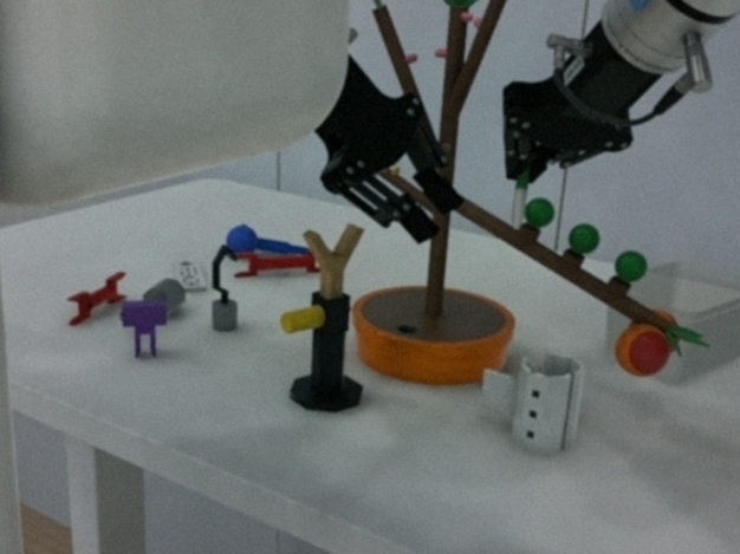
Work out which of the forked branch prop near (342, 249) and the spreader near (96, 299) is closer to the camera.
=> the forked branch prop
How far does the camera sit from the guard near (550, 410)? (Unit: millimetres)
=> 609 mm
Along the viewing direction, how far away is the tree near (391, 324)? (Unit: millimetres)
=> 726 mm
